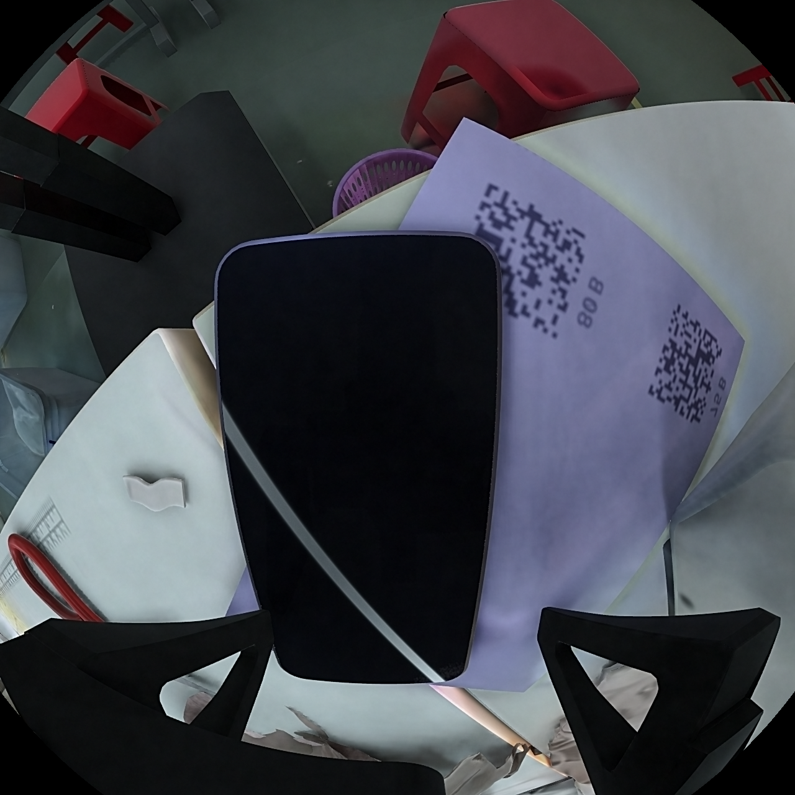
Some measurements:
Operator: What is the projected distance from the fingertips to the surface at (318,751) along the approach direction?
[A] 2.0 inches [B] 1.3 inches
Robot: A
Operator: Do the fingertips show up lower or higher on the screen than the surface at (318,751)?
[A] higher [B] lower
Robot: A
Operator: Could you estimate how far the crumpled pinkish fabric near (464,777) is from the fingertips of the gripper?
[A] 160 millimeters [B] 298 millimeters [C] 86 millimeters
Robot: A
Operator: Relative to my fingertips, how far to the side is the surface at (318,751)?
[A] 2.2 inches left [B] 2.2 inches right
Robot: A
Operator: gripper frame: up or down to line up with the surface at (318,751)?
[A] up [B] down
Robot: B
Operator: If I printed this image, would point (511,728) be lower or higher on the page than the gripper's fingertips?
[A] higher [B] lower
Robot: B
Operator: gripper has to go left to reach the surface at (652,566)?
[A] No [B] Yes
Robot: A
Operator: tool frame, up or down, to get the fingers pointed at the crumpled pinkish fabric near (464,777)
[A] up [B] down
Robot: B
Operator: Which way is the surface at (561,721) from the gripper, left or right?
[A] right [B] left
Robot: A
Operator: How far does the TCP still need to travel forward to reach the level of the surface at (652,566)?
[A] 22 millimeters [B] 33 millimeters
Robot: A
